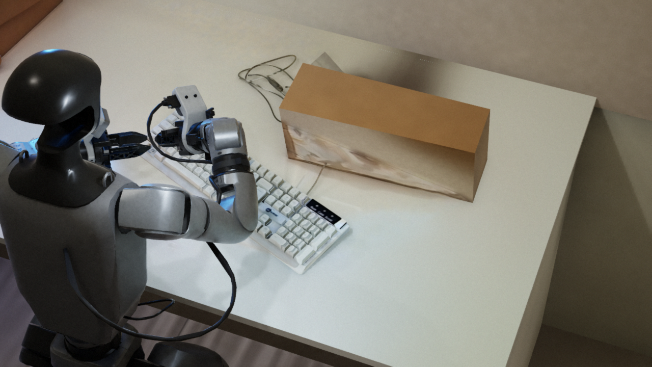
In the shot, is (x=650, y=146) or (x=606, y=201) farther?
(x=606, y=201)

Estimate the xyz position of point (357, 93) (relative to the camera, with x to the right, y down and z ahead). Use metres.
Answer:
(0.057, -0.160, 1.996)

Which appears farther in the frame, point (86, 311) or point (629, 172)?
point (629, 172)

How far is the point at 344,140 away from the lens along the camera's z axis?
6.539 feet

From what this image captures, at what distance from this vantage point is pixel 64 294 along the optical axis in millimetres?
1715

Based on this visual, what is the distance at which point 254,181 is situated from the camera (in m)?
1.83

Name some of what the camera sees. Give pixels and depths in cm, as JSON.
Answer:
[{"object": "brown box", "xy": [336, 110], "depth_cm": 197.0}]

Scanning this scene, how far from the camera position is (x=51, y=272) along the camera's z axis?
1.69 m

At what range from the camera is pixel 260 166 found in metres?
2.06

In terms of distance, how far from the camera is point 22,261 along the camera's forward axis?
1709mm

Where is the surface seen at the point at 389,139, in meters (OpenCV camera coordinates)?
(0.111, -0.076, 1.945)

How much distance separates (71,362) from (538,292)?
0.94m

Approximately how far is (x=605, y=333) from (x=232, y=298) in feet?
4.33

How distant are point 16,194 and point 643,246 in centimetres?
141.1

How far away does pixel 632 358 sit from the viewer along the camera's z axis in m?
2.71

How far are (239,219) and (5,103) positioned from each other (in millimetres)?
422

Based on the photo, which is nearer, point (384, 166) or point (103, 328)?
point (103, 328)

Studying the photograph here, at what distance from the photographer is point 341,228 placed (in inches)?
77.31
